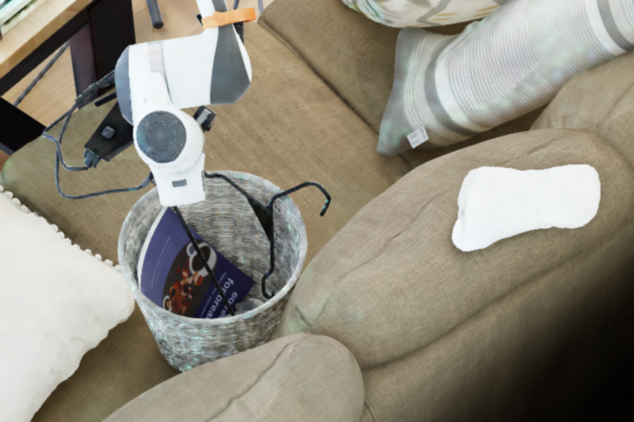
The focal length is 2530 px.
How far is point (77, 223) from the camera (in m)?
4.144
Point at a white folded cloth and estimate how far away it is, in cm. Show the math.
Position in the image: (498, 209)
Opposite edges: (457, 212), (599, 181)
Size in the image = √((599 - 457)² + (212 - 181)²) = 145 px
True size ≈ 21.6 cm
Depth = focal length × true size / size in the image = 2530 × 21.6 / 145 = 376.9 cm
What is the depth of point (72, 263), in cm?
397.5
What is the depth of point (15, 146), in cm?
469.0
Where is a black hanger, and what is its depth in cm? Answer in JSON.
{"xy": [267, 211], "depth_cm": 387.1}
